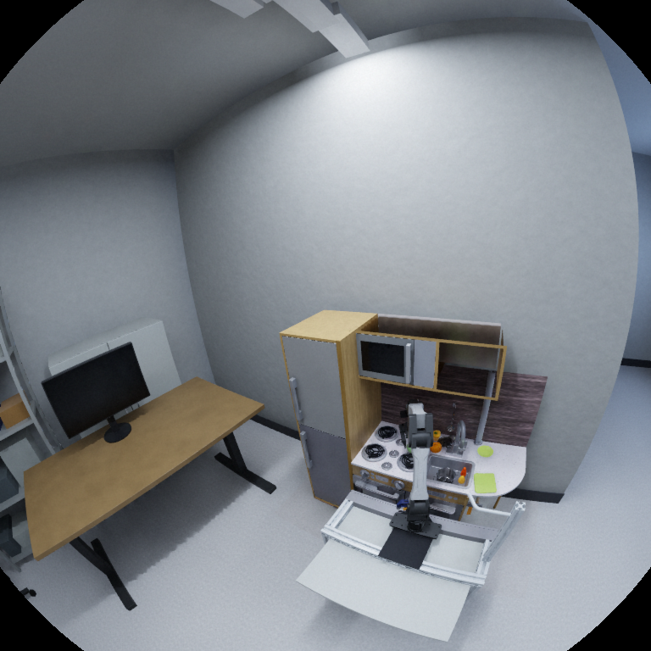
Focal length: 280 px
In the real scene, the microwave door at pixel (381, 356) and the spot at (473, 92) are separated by 126 cm, point to point.
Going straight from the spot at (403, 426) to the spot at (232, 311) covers 154 cm.
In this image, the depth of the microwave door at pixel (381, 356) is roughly 114 cm.
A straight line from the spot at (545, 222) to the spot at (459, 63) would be 82 cm long.
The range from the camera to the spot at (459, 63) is 76 cm.
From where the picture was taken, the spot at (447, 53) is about 76 cm away.
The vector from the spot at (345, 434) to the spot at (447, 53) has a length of 188 cm.
